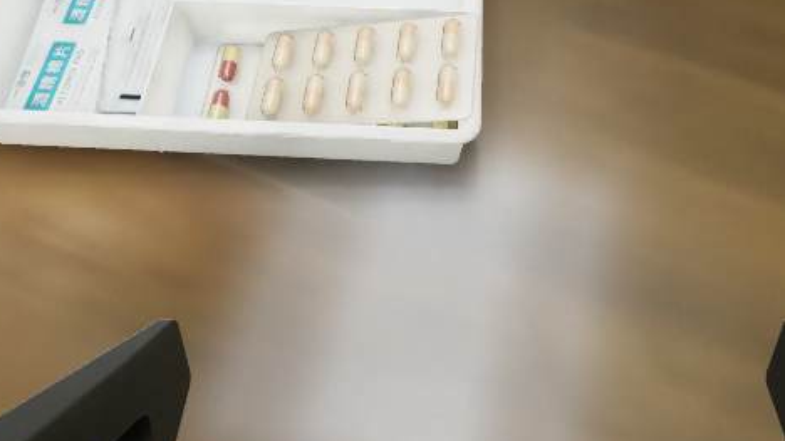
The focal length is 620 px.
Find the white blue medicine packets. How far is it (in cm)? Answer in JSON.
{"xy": [69, 62], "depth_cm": 30.5}
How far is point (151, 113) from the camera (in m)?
0.282
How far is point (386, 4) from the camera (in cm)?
33.8
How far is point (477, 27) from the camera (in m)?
0.286
